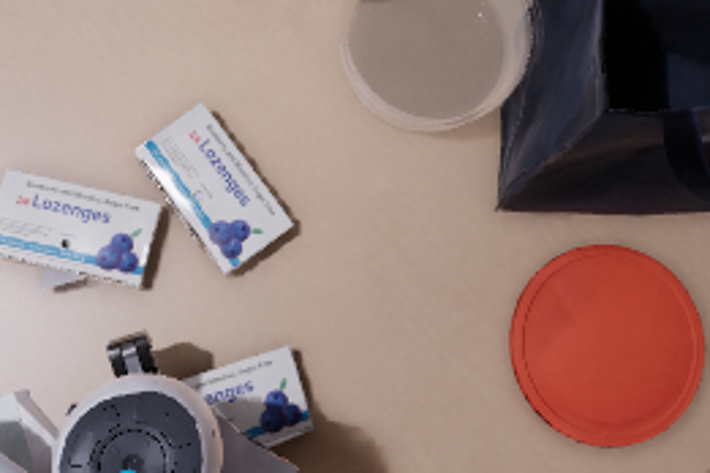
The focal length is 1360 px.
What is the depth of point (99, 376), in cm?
103.1
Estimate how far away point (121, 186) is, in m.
1.066
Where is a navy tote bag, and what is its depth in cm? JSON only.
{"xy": [629, 31], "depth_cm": 111.3}
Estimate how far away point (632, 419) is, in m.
1.071
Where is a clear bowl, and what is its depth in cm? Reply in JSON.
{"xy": [431, 44], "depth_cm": 112.1}
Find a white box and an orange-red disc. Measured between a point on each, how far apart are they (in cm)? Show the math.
White box: pixel (123, 229), depth ≈ 103.0 cm
Orange-red disc: pixel (569, 343), depth ≈ 107.8 cm
Offset in the image plane ≈ 35.7 cm
Depth offset = 107.8 − 103.0 = 4.8 cm
Straight-line distance = √(offset in the image plane² + depth offset²) = √(35.7² + 4.8²) = 36.0 cm
